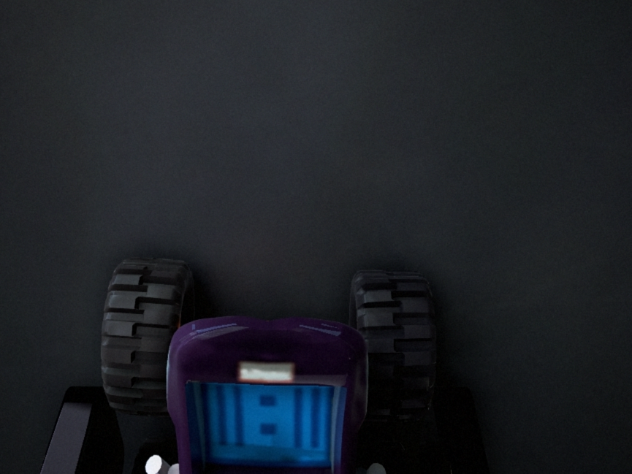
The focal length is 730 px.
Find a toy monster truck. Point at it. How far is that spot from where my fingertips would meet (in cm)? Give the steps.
Where the fingertips would meet: at (272, 402), depth ≈ 13.7 cm
Toy monster truck: at (234, 379), depth ≈ 9.1 cm
Ahead = object depth - fingertip depth = 9.1 - 13.7 = -4.6 cm
Right of the fingertips ≈ -0.3 cm
Down from the fingertips ≈ -1.6 cm
Total distance = sqrt(ahead^2 + right^2 + down^2) = sqrt((-4.6)^2 + (-0.3)^2 + (-1.6)^2) = 4.9 cm
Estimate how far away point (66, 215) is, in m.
0.129
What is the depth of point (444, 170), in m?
0.126
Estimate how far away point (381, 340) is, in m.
0.110
